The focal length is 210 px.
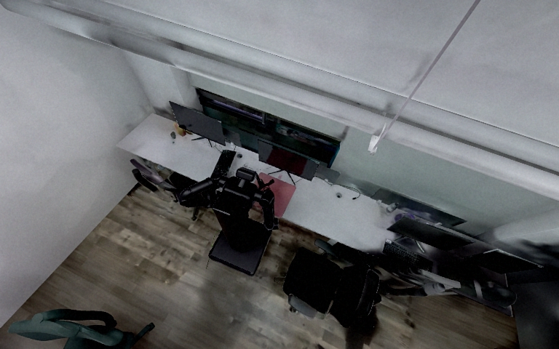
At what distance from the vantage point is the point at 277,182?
2325mm

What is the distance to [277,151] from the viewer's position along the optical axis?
204.7 centimetres

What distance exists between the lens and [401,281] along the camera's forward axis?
77.66 inches

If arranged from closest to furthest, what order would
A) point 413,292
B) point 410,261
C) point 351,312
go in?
point 351,312, point 413,292, point 410,261

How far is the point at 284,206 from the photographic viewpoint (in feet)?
7.137

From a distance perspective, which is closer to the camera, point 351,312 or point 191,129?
point 351,312

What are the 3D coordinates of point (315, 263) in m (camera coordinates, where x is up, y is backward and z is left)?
(-0.919, -2.172, -0.371)

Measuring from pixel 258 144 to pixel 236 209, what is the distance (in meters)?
0.805

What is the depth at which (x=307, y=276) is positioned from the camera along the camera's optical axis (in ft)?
6.930

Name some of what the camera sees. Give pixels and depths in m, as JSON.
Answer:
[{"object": "black monitor", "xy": [203, 129], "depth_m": 2.333}, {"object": "black keyboard", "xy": [224, 167], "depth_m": 2.179}, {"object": "black office chair", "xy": [321, 283], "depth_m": 2.090}]

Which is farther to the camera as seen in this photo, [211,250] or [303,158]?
[211,250]

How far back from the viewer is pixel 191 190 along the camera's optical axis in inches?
64.57

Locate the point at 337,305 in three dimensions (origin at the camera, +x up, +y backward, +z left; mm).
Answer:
(-1110, -1789, -491)

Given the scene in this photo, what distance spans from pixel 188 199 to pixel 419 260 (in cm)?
214.3

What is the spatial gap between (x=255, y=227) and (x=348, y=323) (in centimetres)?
139.1

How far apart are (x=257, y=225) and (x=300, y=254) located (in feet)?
2.162

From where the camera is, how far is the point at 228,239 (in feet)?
6.781

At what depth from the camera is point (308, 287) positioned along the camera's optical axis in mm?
2070
